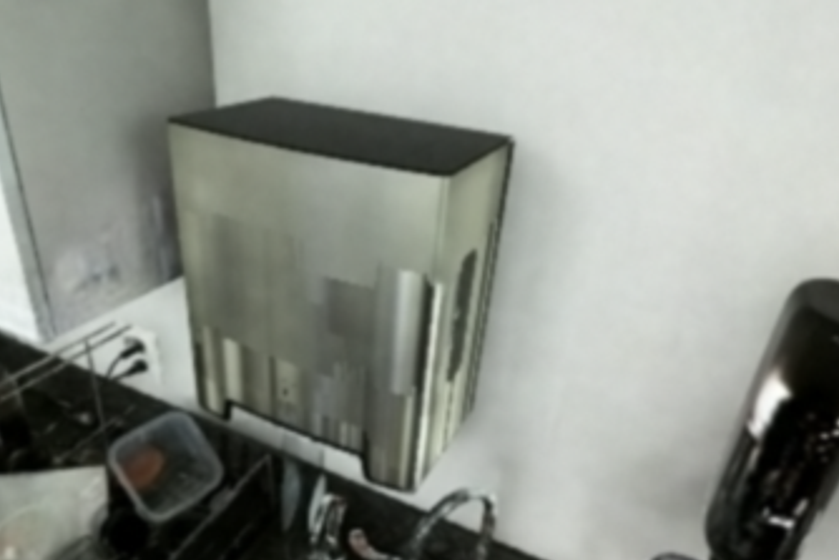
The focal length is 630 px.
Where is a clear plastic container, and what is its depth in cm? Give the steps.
Location: (154, 480)
Edges: (125, 489), (205, 439)
Span in pixels = sqrt((205 - 125)^2 + (489 - 439)^2) = 94 px
Physical span: about 14.6 cm
Depth = focal length * physical span / span in pixels = 630 * 14.6 / 94 = 97.9 cm
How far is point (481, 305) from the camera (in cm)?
76.6
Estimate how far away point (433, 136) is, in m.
0.670
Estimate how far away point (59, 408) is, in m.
1.339
